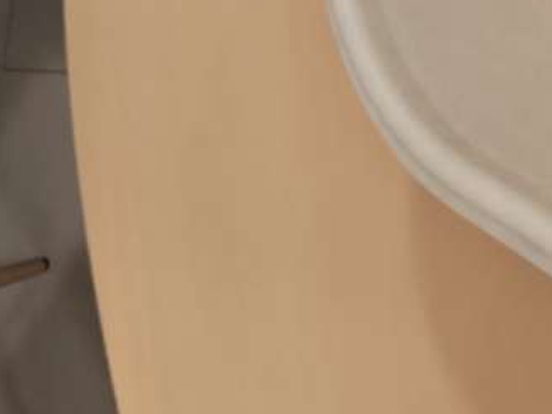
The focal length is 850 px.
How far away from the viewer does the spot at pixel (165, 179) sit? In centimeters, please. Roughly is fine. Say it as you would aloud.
eighteen centimetres
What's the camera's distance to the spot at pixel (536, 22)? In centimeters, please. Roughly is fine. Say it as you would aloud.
ten centimetres
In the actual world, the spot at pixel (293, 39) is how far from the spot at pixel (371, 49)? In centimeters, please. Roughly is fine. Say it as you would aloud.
eight centimetres
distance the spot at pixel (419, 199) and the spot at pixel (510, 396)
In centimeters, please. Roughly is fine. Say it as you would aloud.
three centimetres
